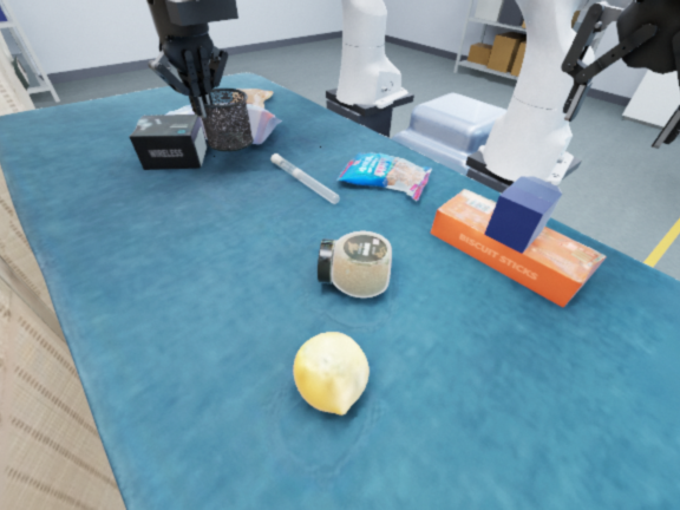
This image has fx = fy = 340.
Operator: I need to know which of the blue block at <515, 227> and the black mesh holder at <221, 143> is farther from the camera.
Robot: the black mesh holder
Operator: depth of the clear spice jar at <358, 274>
Measure in cm.
Robot: 42.3 centimetres
Operator: What's the distance to the orange box at <554, 263> from the camera position in cm?
Robot: 44.6 centimetres
Operator: Is the separation between the yellow lemon at <319, 378> and the camera under 79 centimetres? Write 1 for yes and 0 for no.
Robot: 1
Operator: How far does the black box at <162, 151> lie from the point of view of this shot in cm?
Robot: 67.1 centimetres
Operator: Find out if the point at <103, 203> is farther than 30 centimetres from the camera
Write 1 for yes and 0 for no.
Robot: 1
Operator: Judging from the image, how far is the orange box at <554, 263> from the black box at <162, 151> in cm?
Robot: 69.9 centimetres
Operator: For this image, determine the depth of the point at <189, 119>. Measure in cm.
Robot: 70.6 centimetres
